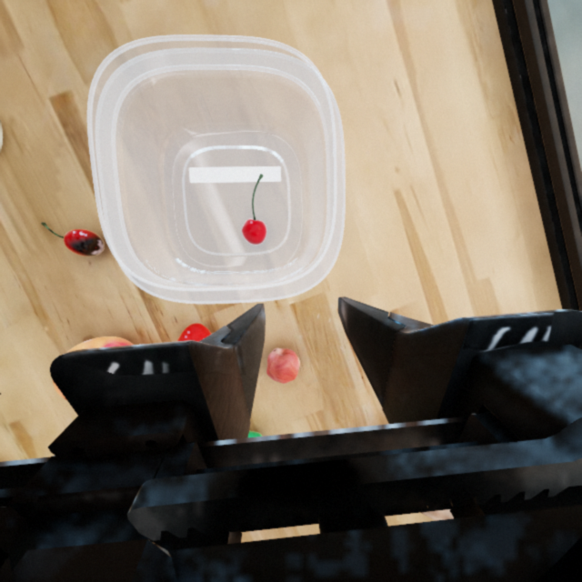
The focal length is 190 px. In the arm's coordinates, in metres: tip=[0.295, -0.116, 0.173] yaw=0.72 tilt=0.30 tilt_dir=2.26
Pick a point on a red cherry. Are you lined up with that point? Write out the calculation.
Red cherry: at (257, 235)
Where the gripper would land: (293, 294)
Offset right in the picture ~ -0.029 m
Offset up in the picture ~ 0.056 m
Picture right, in the arm's axes = (cos(yaw), sin(yaw)) = (cos(0.72), sin(0.72)) = (0.752, 0.659)
Picture up, in the arm's axes = (-sin(yaw), cos(yaw)) = (-0.659, 0.752)
Move = offset right * picture right + offset up * picture up = -0.029 * (0.752, 0.659) + 0.056 * (-0.659, 0.752) = (-0.059, 0.023) m
Goal = tip + move = (0.295, -0.116) + (-0.059, 0.023) = (0.236, -0.093) m
Length of the move = sqrt((-0.059)**2 + 0.023**2) = 0.063 m
Lined up (within 0.02 m)? 0.063 >= 0.02, so no
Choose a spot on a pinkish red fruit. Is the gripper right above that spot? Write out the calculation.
Pinkish red fruit: at (288, 363)
Where the gripper would land: (293, 294)
Offset right in the picture ~ -0.011 m
Offset up in the picture ~ -0.058 m
Picture right, in the arm's axes = (cos(yaw), sin(yaw)) = (cos(0.72), sin(0.72)) = (0.752, 0.659)
Picture up, in the arm's axes = (-sin(yaw), cos(yaw)) = (-0.659, 0.752)
Move = offset right * picture right + offset up * picture up = -0.011 * (0.752, 0.659) + (-0.058) * (-0.659, 0.752) = (0.030, -0.051) m
Goal = tip + move = (0.295, -0.116) + (0.030, -0.051) = (0.325, -0.167) m
Length of the move = sqrt(0.030**2 + (-0.051)**2) = 0.059 m
Lined up (within 0.02 m)? 0.059 >= 0.02, so no
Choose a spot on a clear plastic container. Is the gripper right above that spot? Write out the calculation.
Clear plastic container: at (189, 139)
Where the gripper would land: (293, 294)
Offset right in the picture ~ -0.086 m
Offset up in the picture ~ 0.150 m
Picture right, in the arm's axes = (cos(yaw), sin(yaw)) = (cos(0.72), sin(0.72)) = (0.752, 0.659)
Picture up, in the arm's axes = (-sin(yaw), cos(yaw)) = (-0.659, 0.752)
Move = offset right * picture right + offset up * picture up = -0.086 * (0.752, 0.659) + 0.150 * (-0.659, 0.752) = (-0.164, 0.056) m
Goal = tip + move = (0.295, -0.116) + (-0.164, 0.056) = (0.131, -0.060) m
Length of the move = sqrt((-0.164)**2 + 0.056**2) = 0.173 m
Lined up (within 0.02 m)? 0.173 >= 0.02, so no
